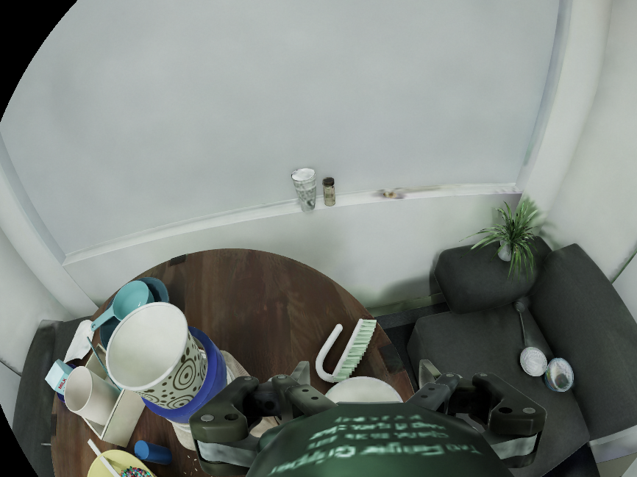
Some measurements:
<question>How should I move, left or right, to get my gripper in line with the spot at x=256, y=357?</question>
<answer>For the spot at x=256, y=357, it's left.</answer>
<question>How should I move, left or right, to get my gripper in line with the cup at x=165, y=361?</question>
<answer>For the cup at x=165, y=361, it's left.</answer>
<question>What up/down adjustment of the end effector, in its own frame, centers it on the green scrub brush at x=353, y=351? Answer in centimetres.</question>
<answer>In the end effector's frame, the vertical correction needed to align with the green scrub brush at x=353, y=351 is 3.8 cm down.</answer>
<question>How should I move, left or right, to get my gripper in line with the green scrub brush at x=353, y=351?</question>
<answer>For the green scrub brush at x=353, y=351, it's left.</answer>
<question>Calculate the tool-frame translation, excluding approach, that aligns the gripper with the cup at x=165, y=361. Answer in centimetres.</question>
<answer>It's 20.7 cm to the left and 2.1 cm down in the gripper's frame.</answer>
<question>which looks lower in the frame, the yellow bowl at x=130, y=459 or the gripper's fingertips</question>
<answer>In the frame, the yellow bowl at x=130, y=459 appears lower than the gripper's fingertips.</answer>
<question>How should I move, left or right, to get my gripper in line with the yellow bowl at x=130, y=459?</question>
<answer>For the yellow bowl at x=130, y=459, it's left.</answer>
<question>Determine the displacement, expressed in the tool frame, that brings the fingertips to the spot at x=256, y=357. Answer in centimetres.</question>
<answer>The hand-frame displacement from the fingertips to the spot at x=256, y=357 is 16.7 cm to the left, 5.7 cm down and 20.6 cm forward.</answer>
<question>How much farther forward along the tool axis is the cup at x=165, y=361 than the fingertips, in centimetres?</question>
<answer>Close to 3.1 cm.</answer>
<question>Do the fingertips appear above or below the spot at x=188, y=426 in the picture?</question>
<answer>In the picture, the fingertips are above the spot at x=188, y=426.</answer>
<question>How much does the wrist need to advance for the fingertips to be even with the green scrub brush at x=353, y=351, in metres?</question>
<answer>Around 0.201 m to go.</answer>
